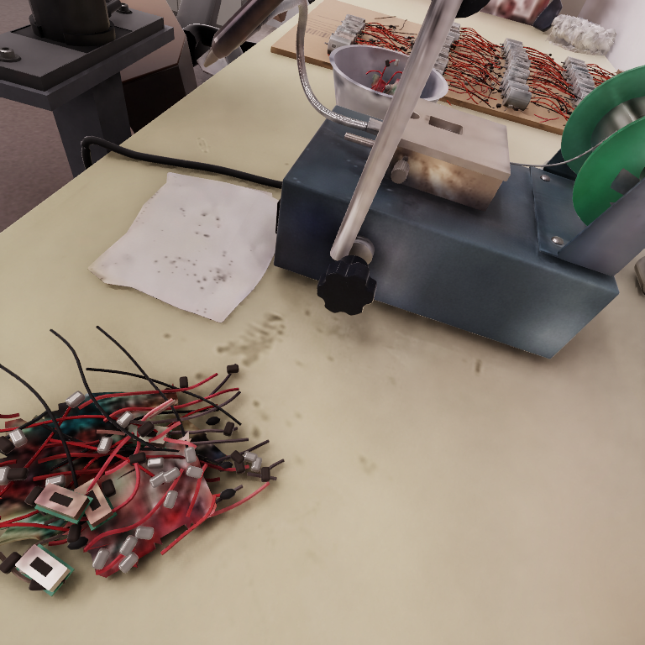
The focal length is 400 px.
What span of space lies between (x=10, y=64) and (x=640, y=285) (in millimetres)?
528

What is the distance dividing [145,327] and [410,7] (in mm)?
959

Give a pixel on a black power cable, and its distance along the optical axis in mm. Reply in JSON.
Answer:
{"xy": [265, 182], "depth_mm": 319}

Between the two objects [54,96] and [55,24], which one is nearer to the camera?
[54,96]

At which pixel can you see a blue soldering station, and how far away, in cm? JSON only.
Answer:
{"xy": [528, 252], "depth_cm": 21.0}

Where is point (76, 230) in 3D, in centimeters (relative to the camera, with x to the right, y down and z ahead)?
(-15.5, -5.8, 25.4)

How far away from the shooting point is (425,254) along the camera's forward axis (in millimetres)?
218

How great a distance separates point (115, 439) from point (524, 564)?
0.591 ft

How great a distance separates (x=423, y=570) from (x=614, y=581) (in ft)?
0.287

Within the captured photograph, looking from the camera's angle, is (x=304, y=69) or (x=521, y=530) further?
(x=304, y=69)

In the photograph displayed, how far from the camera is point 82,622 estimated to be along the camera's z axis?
136 millimetres

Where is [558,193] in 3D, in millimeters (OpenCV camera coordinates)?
(147, -81, 252)

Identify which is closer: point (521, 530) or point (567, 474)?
point (521, 530)

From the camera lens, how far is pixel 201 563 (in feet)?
0.502

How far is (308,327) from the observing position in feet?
0.777

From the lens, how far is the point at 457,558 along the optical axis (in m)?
0.170

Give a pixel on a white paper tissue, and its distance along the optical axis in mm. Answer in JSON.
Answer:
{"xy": [214, 241], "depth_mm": 264}

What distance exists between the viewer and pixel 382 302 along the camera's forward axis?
10.30 inches

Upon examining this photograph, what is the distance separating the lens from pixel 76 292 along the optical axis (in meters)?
0.223

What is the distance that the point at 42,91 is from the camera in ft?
1.051
